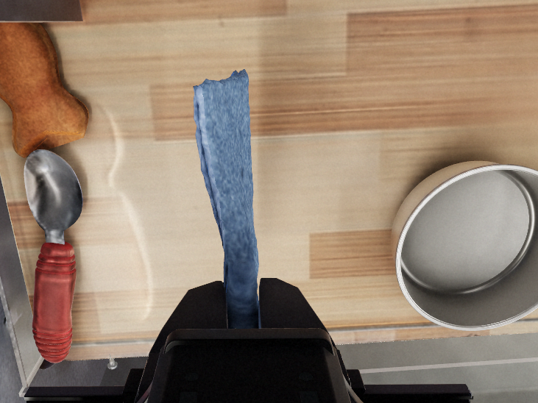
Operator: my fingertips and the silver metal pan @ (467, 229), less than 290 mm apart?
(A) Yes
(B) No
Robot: (A) Yes
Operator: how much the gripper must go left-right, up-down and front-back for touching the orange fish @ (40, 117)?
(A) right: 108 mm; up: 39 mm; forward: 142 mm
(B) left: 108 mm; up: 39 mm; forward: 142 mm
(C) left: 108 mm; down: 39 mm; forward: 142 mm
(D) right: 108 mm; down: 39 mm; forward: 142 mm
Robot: (B) left: 108 mm; up: 39 mm; forward: 142 mm
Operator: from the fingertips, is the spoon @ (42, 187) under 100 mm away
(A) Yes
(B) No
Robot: (B) No
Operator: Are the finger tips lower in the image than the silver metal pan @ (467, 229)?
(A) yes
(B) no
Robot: (A) yes
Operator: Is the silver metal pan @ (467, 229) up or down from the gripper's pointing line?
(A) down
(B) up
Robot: (A) down
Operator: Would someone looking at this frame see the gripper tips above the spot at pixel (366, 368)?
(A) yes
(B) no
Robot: (A) yes
